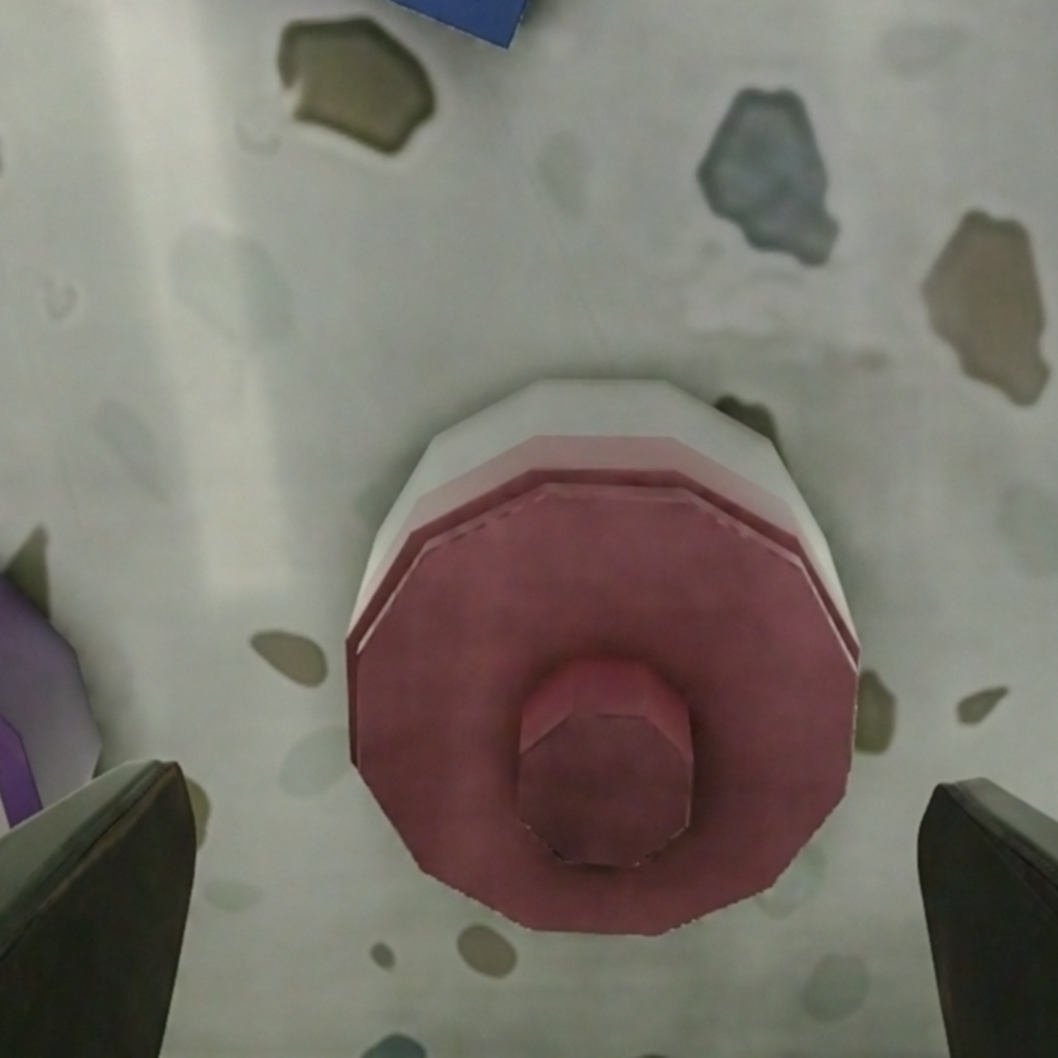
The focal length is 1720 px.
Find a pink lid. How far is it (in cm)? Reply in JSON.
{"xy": [637, 716], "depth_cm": 14.7}
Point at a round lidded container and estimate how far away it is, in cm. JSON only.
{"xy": [516, 434], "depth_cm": 16.6}
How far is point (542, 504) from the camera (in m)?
0.152
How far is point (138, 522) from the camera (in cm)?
18.8
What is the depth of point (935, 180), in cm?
17.1
